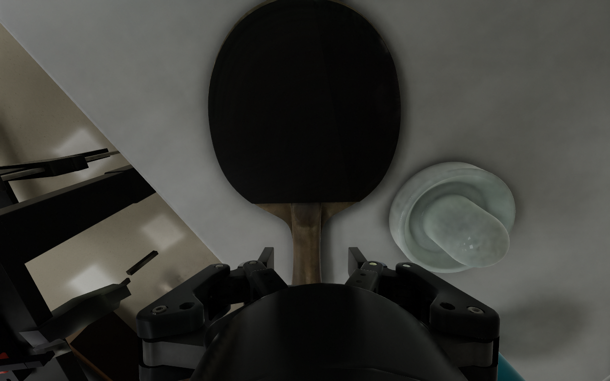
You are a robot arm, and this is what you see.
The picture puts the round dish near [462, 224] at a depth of 7.1 inches.
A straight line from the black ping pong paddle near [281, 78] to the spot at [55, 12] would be 6.8 inches long.
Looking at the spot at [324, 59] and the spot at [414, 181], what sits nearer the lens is the spot at [324, 59].
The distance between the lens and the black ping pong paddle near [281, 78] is 7.4 inches.
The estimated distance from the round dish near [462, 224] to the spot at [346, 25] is 6.6 inches.
